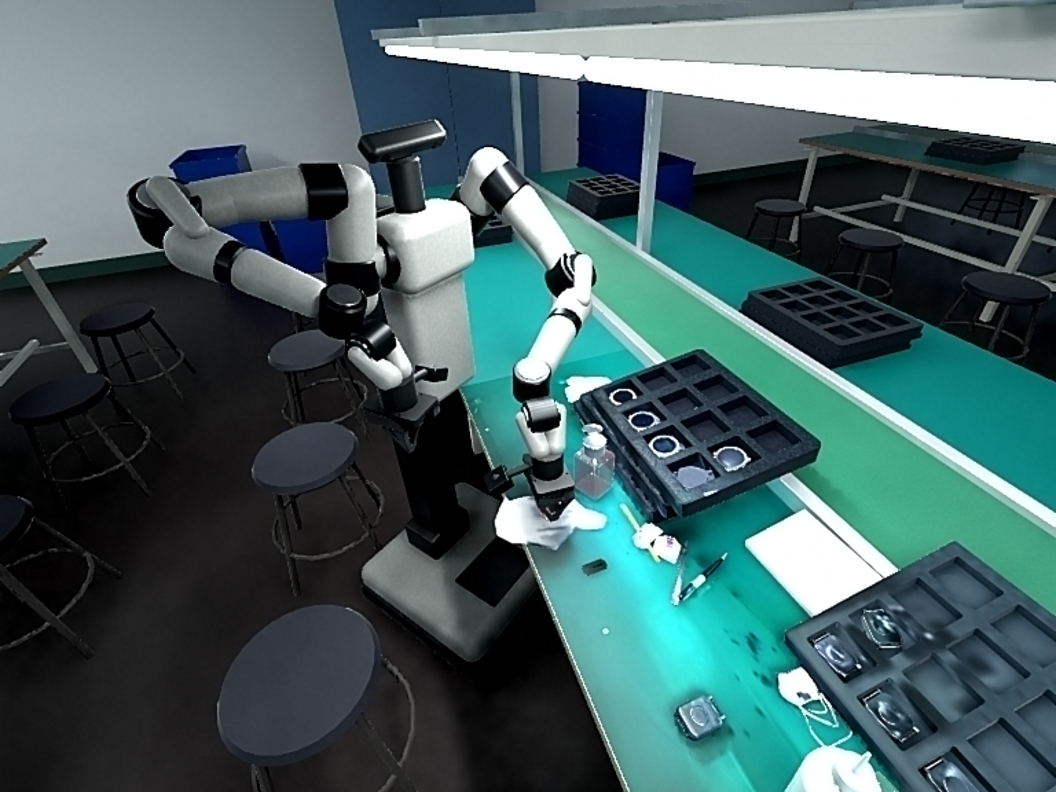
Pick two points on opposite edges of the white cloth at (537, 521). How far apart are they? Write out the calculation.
Actual size: about 17.5 cm
Edges: (496, 518), (591, 527)
Apparent size = sqrt((591 - 496)^2 + (527 - 518)^2) = 95 px
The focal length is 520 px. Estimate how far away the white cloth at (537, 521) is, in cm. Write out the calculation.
Depth = focal length * actual size / apparent size = 520 * 17.5 / 95 = 95.8 cm
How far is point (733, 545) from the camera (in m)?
0.894
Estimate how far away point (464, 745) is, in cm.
133.3
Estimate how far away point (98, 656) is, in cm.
158.1
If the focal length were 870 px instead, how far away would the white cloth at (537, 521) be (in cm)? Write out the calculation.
Depth = focal length * actual size / apparent size = 870 * 17.5 / 95 = 160.3 cm
